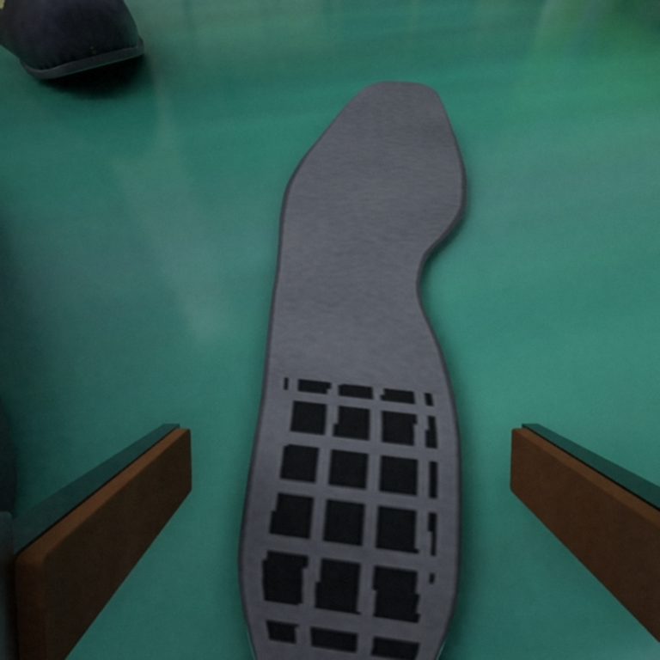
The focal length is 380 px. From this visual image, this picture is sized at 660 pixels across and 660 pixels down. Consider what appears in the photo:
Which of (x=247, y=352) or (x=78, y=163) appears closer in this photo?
(x=247, y=352)

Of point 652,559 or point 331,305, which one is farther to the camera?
point 331,305

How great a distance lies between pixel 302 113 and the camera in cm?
24.9

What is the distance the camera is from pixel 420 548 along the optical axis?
9.5cm

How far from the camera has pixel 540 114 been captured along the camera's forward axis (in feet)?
0.82

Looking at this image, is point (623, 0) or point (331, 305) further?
point (623, 0)

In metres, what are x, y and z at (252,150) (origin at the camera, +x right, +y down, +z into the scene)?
(-0.045, -0.105, 0.223)

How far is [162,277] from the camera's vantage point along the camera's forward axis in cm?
16.5

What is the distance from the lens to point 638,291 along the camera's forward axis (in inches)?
6.35

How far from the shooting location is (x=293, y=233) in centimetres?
17.3

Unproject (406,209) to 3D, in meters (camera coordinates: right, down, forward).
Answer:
(0.037, -0.058, 0.183)

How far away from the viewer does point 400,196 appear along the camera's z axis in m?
0.19

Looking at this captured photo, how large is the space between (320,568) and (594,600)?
0.07 metres

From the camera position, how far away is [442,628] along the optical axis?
8.6 cm

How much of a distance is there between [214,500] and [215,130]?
216mm

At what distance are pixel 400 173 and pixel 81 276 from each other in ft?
0.52

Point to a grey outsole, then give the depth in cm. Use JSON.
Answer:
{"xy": [377, 489], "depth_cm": 10.3}

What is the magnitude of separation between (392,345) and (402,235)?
65mm
